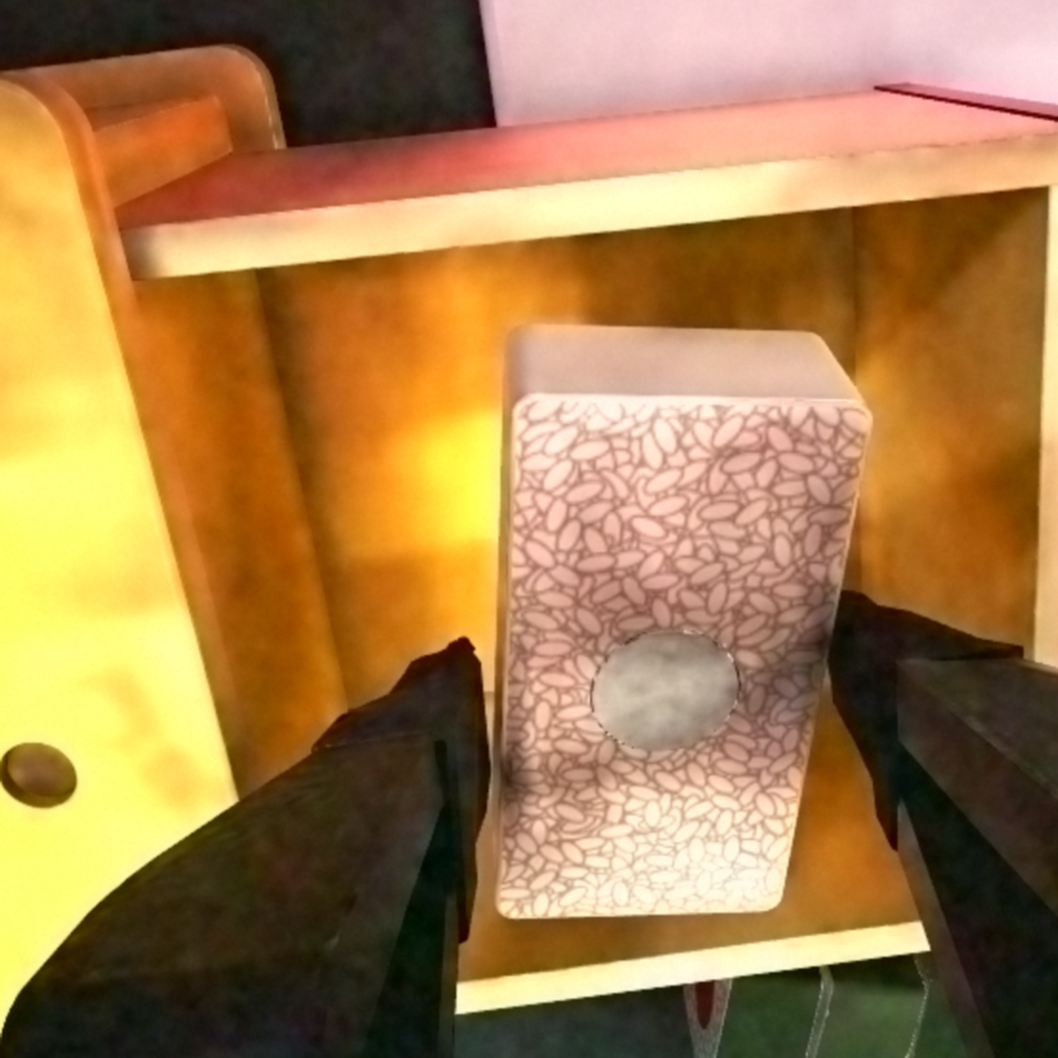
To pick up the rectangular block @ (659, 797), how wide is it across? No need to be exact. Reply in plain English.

My estimate is 0.04 metres.

